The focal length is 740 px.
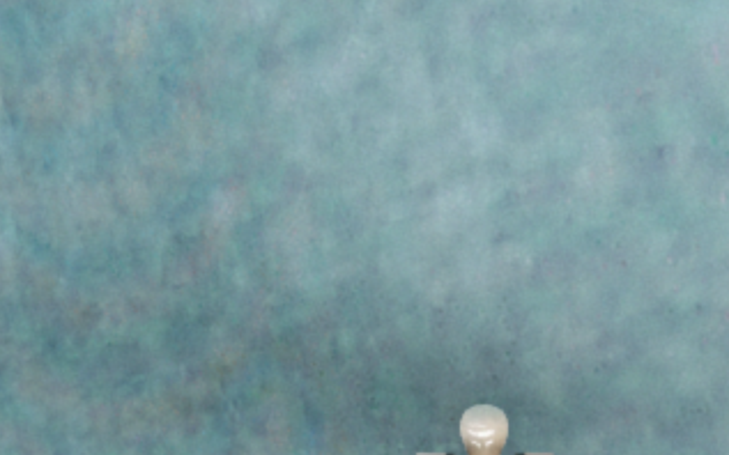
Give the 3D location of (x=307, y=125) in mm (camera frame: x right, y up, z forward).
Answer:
(-13, 26, 187)

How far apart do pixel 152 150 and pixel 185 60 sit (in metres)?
0.03

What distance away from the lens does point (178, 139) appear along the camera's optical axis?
0.20 meters

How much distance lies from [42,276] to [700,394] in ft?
0.59

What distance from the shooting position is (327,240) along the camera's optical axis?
0.634ft

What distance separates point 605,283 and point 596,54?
0.05 metres

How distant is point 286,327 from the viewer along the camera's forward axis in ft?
0.67

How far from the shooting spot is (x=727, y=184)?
154 millimetres

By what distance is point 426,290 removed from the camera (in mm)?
187

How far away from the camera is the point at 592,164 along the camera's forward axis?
0.16 m

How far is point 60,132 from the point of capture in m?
0.21

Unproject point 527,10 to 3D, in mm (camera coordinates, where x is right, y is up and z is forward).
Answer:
(38, 50, 160)

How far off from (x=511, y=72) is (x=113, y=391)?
0.481 ft

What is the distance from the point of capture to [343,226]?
191 millimetres

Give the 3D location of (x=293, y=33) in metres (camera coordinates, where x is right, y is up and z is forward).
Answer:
(-0.017, 0.049, 0.183)

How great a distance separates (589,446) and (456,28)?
10.7 cm

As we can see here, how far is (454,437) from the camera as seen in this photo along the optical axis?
0.637ft

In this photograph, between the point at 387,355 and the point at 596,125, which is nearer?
the point at 596,125

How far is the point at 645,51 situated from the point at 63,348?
0.595 feet
